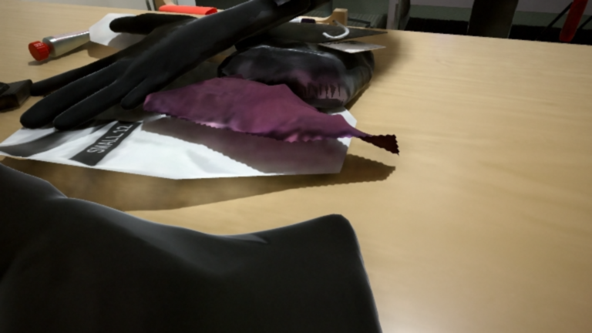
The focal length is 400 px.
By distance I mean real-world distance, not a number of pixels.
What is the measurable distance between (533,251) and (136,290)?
166 mm

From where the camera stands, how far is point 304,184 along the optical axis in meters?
0.22

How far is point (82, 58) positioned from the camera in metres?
0.38

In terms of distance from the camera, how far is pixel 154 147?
23.2 centimetres

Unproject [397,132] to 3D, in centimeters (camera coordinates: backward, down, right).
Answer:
(-25.7, -2.2, 6.5)

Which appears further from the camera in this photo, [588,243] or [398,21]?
[398,21]

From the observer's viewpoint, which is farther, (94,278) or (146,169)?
(146,169)

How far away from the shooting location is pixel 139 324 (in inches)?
2.99

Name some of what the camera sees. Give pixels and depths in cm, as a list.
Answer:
- small tube (73,41): 38.8 cm
- purple cloth (275,105): 23.4 cm
- black glove (176,52): 27.4 cm

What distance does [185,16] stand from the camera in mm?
334

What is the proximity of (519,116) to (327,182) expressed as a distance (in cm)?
14.9

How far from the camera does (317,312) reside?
102 millimetres

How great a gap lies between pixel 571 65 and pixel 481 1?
1.773 feet

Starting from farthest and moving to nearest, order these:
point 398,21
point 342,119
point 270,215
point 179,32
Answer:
point 398,21
point 179,32
point 342,119
point 270,215

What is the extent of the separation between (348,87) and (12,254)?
0.22 metres

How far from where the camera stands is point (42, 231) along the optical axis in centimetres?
10.0

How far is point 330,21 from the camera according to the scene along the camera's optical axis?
2.216 feet

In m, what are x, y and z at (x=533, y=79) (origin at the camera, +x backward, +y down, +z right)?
(-0.315, -0.069, 0.186)
